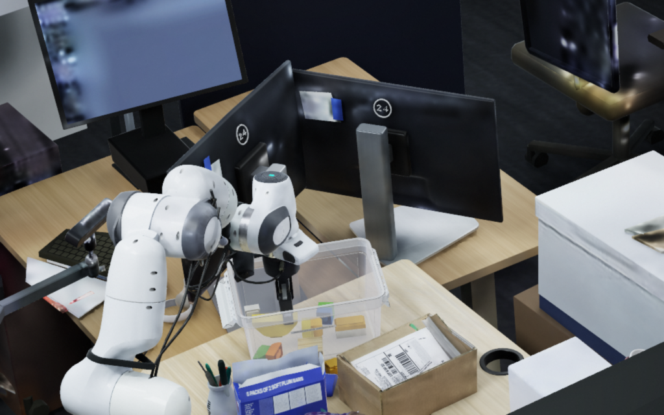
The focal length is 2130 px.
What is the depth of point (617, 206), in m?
4.643
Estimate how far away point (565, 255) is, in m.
4.673
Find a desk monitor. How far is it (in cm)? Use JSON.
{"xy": [368, 132], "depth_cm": 475.6}
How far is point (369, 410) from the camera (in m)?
4.251
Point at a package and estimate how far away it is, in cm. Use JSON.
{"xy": [399, 381], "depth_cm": 426.7}
